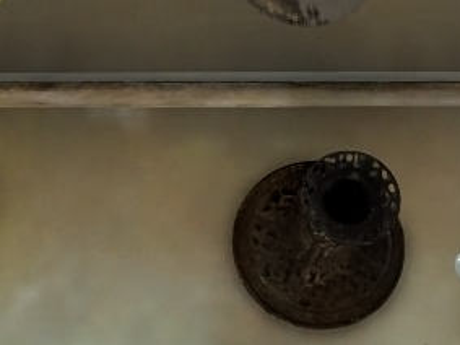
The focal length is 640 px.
the dark candle stand at pixel (x=308, y=240) width across: 0.094 metres.
the dark candle stand at pixel (x=308, y=240) distance from lens: 0.319 metres.
